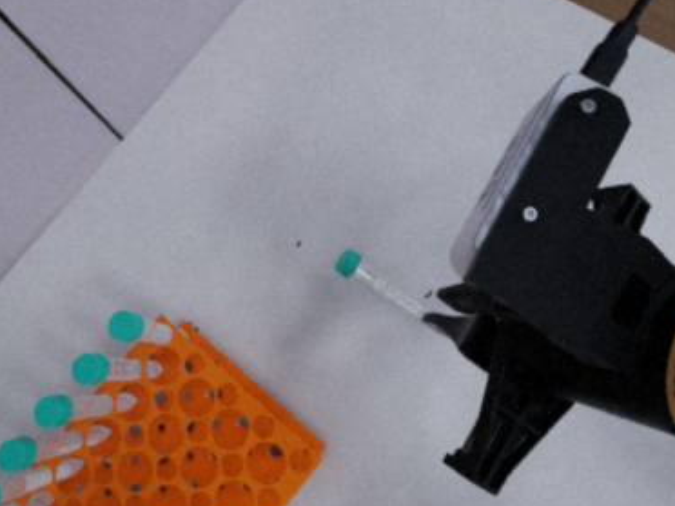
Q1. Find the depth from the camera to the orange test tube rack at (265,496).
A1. 31.6 cm

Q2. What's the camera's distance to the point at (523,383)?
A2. 20.1 cm

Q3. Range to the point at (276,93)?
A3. 43.5 cm

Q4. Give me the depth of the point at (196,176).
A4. 41.0 cm

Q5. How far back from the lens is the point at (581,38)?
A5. 44.6 cm

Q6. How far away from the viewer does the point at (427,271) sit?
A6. 38.1 cm

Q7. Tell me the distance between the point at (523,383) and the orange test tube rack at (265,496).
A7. 23.5 cm

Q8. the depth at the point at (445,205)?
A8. 39.9 cm

